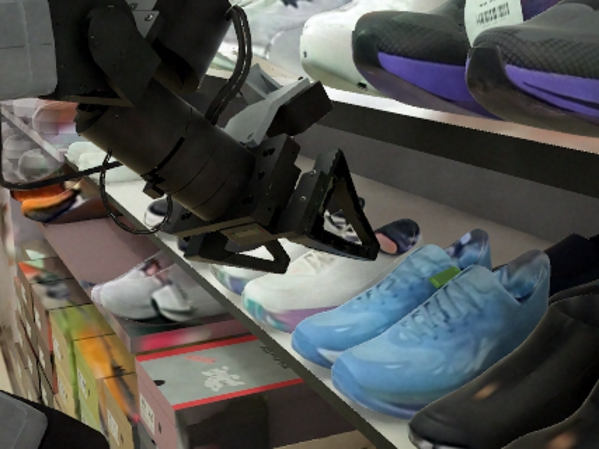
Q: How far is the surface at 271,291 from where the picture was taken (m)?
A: 1.023 meters.
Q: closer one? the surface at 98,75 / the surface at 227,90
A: The surface at 98,75, I think.
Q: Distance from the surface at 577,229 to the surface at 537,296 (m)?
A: approx 0.527 meters
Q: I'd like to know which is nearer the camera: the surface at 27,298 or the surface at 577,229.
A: The nearer one is the surface at 577,229.
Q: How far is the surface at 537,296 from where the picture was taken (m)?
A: I'd estimate 0.873 meters.
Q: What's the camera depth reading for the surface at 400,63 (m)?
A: Close to 0.578 meters.
